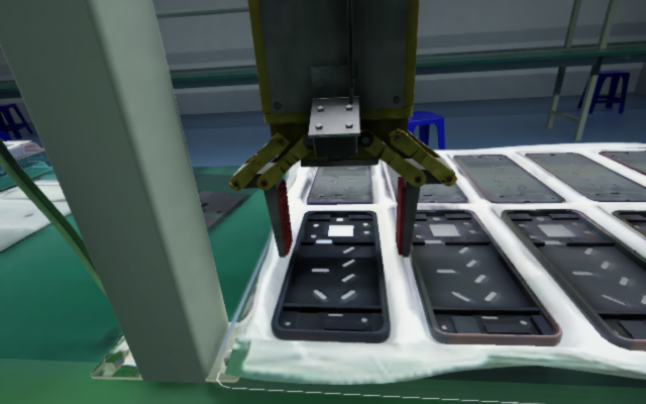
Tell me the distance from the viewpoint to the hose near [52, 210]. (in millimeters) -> Approximately 204 mm.
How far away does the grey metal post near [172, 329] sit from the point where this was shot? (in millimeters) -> Approximately 183 mm.
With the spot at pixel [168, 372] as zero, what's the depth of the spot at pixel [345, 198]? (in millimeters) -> Approximately 176 mm.
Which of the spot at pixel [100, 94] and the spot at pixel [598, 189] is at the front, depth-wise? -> The spot at pixel [100, 94].
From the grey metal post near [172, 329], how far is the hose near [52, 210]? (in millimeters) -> Approximately 106 mm.
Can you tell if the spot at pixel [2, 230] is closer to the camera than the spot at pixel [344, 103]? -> No.
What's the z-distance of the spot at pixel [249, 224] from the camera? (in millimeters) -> Approximately 375 mm.
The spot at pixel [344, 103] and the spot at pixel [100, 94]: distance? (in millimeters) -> Approximately 117 mm.
